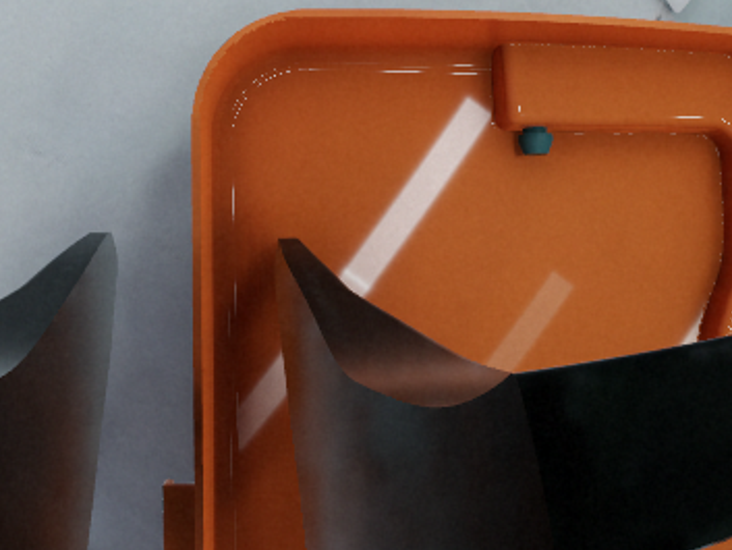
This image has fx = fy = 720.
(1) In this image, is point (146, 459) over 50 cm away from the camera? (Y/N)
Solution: N
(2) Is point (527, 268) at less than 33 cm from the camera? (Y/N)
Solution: Y
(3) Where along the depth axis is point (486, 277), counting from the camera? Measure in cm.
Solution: 17.1
